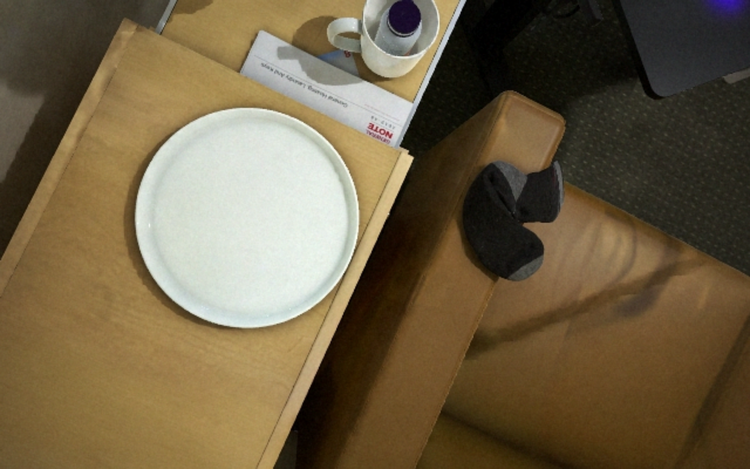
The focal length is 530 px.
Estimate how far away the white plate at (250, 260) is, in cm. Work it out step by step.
True size ≈ 26.4 cm
Edge pixels: (135, 218), (358, 218)
Apparent size = 358 - 135 = 223 px
Distance from the camera = focal length × true size / apparent size = 530 × 26.4 / 223 = 62.7 cm
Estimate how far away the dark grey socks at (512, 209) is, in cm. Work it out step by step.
True size ≈ 15.4 cm
Edge pixels: (512, 165), (512, 281)
Apparent size = 281 - 165 = 116 px
Distance from the camera = focal length × true size / apparent size = 530 × 15.4 / 116 = 70.4 cm
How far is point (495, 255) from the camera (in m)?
0.70
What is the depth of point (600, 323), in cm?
100.5
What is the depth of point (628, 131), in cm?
150.9
